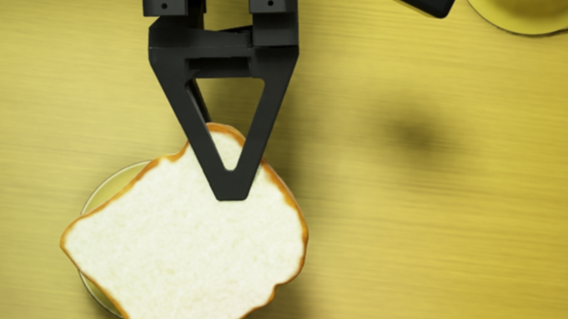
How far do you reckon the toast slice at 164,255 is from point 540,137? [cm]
Looks like 25.6 centimetres.
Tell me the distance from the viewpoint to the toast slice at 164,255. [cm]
50.4 centimetres or so.
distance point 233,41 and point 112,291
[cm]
Looks like 13.7 centimetres.
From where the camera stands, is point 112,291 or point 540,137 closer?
Closer: point 112,291
